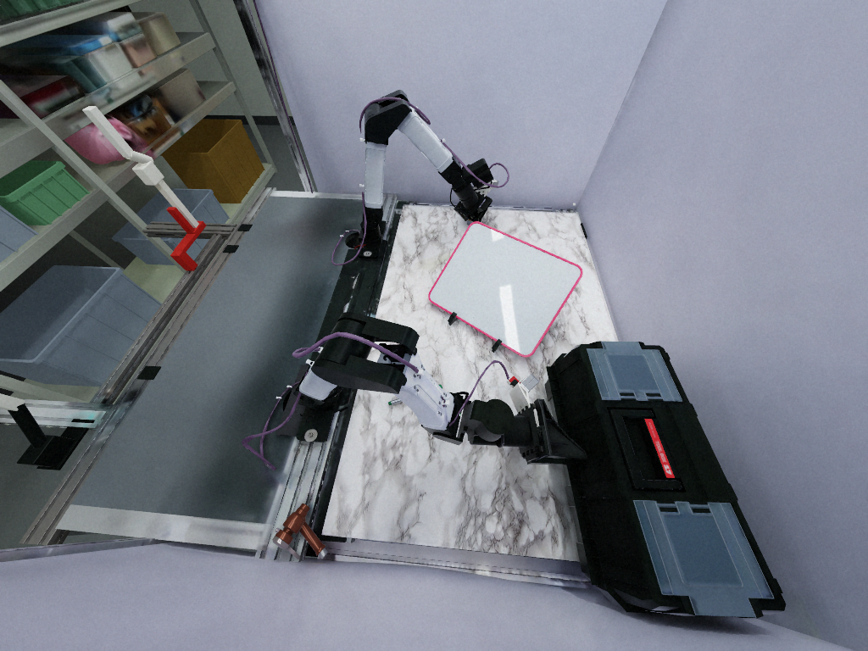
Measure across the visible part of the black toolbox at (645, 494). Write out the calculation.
True size ≈ 24.9 cm
Edges: (575, 528), (717, 460)
Size in the image = √((717 − 575)² + (528 − 460)²) = 157 px
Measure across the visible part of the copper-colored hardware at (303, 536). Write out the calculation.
True size ≈ 10.2 cm
Edges: (286, 519), (323, 557)
Size in the image = √((323 − 286)² + (557 − 519)²) = 53 px
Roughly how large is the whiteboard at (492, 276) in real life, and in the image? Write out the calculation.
True size ≈ 35.0 cm
Edges: (452, 252), (557, 315)
Size in the image = √((557 − 452)² + (315 − 252)²) = 122 px
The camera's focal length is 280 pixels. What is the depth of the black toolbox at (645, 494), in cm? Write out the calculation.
Distance = focal length × true size / size in the image = 280 × 24.9 / 157 = 44.4 cm
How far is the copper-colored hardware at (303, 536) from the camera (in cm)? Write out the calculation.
Distance = focal length × true size / size in the image = 280 × 10.2 / 53 = 53.9 cm
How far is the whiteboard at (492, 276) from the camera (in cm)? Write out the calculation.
Distance = focal length × true size / size in the image = 280 × 35.0 / 122 = 80.3 cm
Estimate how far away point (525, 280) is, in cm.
77.9
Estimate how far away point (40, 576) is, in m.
0.33
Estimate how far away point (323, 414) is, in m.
0.69
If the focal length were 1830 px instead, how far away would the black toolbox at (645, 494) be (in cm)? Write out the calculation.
Distance = focal length × true size / size in the image = 1830 × 24.9 / 157 = 290.2 cm
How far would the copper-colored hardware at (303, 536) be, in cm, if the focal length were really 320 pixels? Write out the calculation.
Distance = focal length × true size / size in the image = 320 × 10.2 / 53 = 61.6 cm
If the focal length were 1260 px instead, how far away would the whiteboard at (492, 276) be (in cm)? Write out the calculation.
Distance = focal length × true size / size in the image = 1260 × 35.0 / 122 = 361.5 cm
